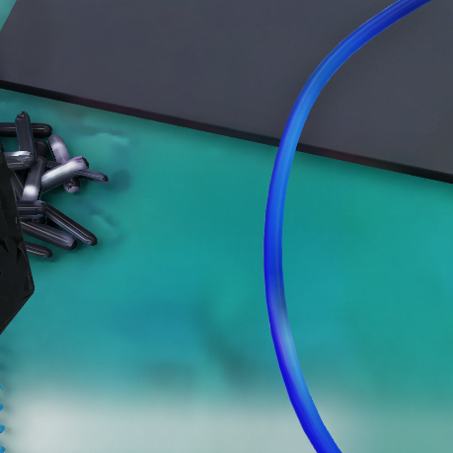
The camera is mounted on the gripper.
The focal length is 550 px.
What is the lateral distance, with direction, from the gripper tips to the point at (295, 326)?
Right 0.7 centimetres
How much more must the gripper move forward for its fingers to be level with the point at (295, 326)?
A) 11.4 centimetres
B) 7.7 centimetres
B) 7.7 centimetres
on the wrist cam picture how far up or down is the point at (295, 326) from where the fingers aim
A) down 6.9 centimetres
B) up 6.9 centimetres
A) down 6.9 centimetres
